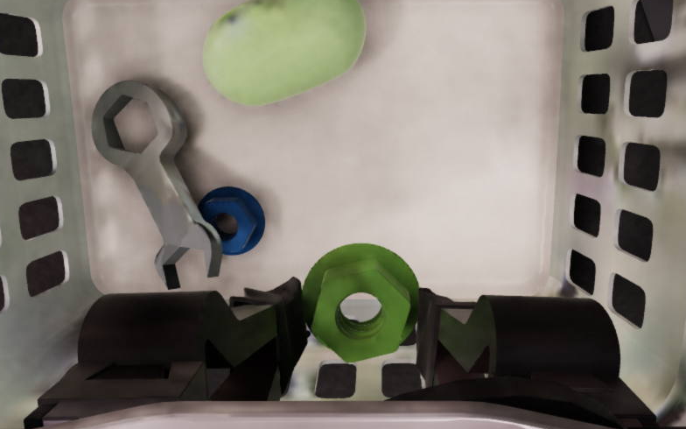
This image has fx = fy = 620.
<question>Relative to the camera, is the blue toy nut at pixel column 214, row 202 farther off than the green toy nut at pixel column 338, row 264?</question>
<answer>Yep.</answer>
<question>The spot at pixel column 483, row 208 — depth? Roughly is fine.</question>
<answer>11 inches.</answer>
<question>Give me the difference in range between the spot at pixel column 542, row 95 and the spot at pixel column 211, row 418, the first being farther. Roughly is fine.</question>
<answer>9 inches.</answer>
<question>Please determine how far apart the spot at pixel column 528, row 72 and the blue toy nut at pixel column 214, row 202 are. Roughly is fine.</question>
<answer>6 inches.</answer>
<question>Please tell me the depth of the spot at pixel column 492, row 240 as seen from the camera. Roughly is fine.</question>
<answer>11 inches.</answer>
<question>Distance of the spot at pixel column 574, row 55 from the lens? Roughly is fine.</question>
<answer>10 inches.</answer>
